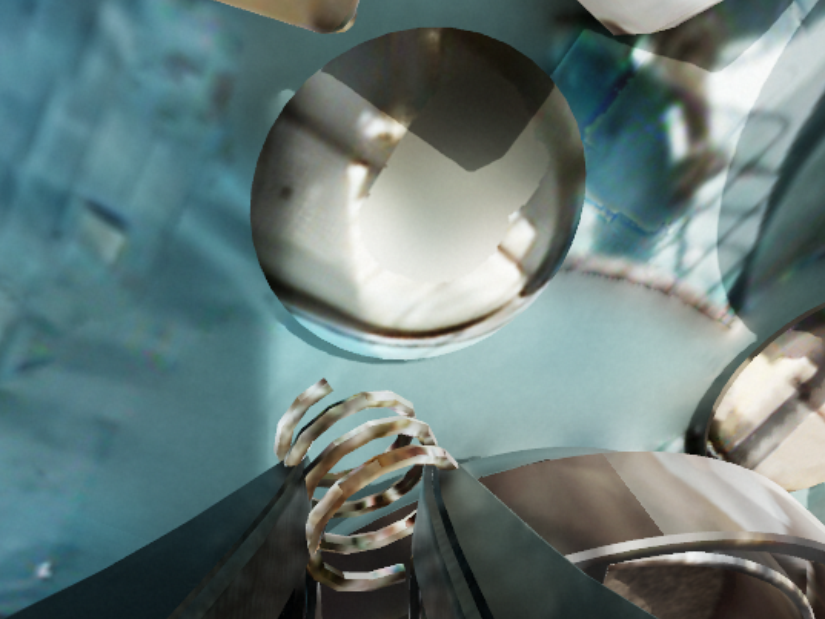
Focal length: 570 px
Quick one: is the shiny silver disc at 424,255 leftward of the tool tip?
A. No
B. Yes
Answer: A
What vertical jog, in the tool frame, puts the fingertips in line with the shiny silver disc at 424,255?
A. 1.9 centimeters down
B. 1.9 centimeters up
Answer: B
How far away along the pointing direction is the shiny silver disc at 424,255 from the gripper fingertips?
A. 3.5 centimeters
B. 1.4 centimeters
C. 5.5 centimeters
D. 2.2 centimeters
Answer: C
